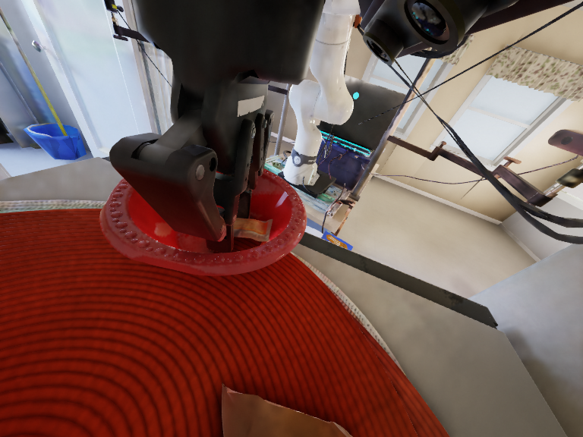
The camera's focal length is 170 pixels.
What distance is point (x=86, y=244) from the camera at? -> Around 0.138 meters.
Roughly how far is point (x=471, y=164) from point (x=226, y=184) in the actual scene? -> Around 0.804 meters.
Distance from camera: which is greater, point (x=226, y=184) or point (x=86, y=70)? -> Point (x=86, y=70).
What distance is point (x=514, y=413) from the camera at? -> Around 0.136 meters.
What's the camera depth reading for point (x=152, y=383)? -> Around 0.092 meters.
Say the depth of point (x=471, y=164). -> Around 0.577 meters.
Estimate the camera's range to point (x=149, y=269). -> Around 0.134 meters.
